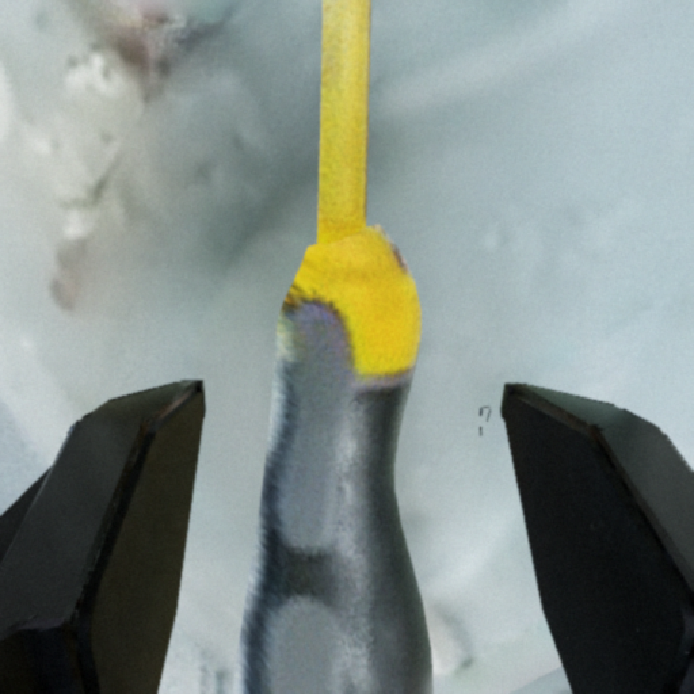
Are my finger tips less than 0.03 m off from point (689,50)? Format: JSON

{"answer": false}

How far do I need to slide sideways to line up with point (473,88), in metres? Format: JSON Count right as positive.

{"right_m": 0.018}

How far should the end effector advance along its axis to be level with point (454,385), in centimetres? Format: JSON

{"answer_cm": 0.9}

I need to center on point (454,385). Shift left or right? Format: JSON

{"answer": "right"}

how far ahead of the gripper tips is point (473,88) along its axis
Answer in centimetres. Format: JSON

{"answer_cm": 2.2}

